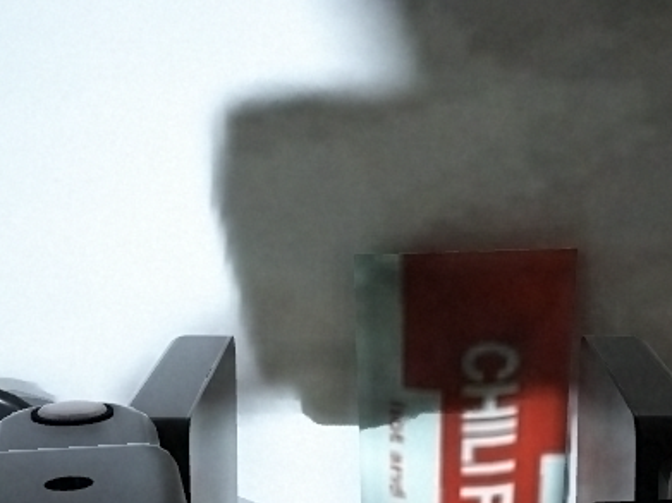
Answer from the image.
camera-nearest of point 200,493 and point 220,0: point 200,493
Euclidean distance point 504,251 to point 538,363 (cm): 1.6
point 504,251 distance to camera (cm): 15.7
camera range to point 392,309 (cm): 16.2
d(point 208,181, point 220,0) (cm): 2.1
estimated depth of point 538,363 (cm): 16.4
